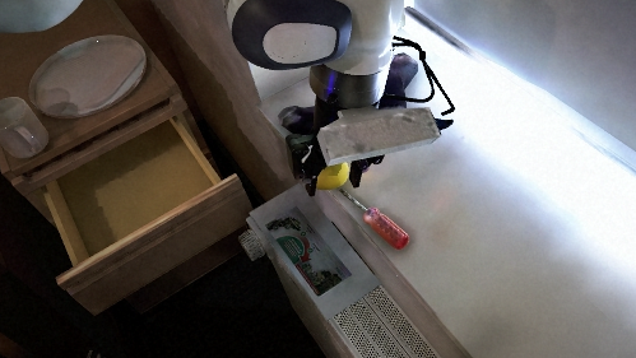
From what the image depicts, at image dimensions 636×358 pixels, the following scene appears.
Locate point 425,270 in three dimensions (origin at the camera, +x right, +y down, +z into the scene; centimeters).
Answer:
(15.7, 13.5, 80.6)

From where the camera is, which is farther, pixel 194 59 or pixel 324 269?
pixel 194 59

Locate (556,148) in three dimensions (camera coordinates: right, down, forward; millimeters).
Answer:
(396, -51, 909)

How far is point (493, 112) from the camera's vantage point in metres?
0.98

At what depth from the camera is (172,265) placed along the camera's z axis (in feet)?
3.89

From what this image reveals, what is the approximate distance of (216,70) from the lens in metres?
1.36

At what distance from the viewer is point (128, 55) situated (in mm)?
1327

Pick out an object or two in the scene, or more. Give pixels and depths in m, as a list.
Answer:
- cup (12, 134): 1.106 m
- plate (112, 63): 1.317 m
- red screwdriver (398, 241): 0.816 m
- ribbed knob (252, 243): 1.122 m

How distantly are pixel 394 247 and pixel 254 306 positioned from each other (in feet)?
3.17

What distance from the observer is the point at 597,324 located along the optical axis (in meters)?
0.71

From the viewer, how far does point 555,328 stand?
2.359 feet

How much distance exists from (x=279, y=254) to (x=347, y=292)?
0.522ft

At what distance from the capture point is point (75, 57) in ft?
4.44

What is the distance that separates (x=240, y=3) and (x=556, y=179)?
0.60 m

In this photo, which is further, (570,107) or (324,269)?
(324,269)

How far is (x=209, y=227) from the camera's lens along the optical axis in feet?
3.85

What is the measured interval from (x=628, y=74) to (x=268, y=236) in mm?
685

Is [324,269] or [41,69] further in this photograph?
[41,69]
